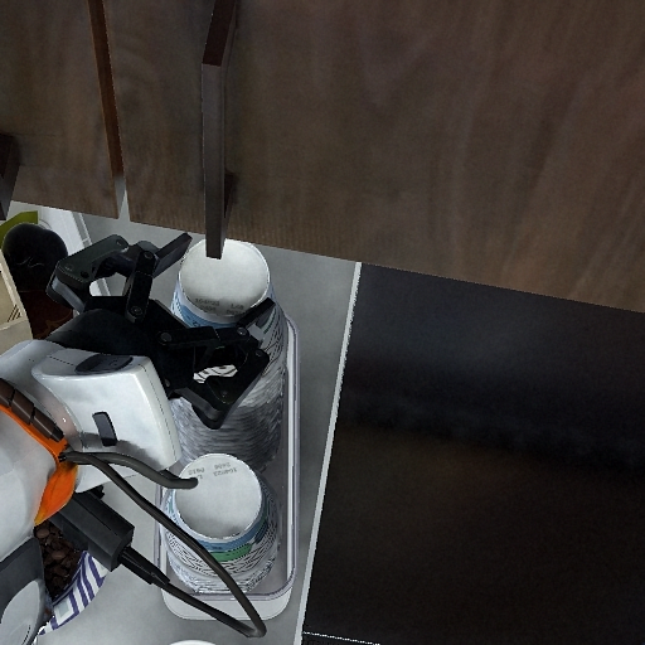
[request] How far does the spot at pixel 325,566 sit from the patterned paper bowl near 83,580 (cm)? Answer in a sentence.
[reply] That's roughly 44.7 cm.
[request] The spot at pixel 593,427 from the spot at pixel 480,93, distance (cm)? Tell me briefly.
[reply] ~38.8 cm
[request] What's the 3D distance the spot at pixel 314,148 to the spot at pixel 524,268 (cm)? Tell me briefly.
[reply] About 14.9 cm.
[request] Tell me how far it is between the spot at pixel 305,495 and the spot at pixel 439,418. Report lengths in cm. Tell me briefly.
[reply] Approximately 45.4 cm.
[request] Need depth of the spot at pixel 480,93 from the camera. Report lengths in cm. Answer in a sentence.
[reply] It's roughly 77.3 cm from the lens.
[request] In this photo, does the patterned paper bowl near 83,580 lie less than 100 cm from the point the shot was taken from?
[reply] nope
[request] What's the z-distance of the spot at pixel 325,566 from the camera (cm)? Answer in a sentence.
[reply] It's about 108.2 cm away.
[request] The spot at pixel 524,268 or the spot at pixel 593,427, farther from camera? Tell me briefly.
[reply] Probably the spot at pixel 593,427.
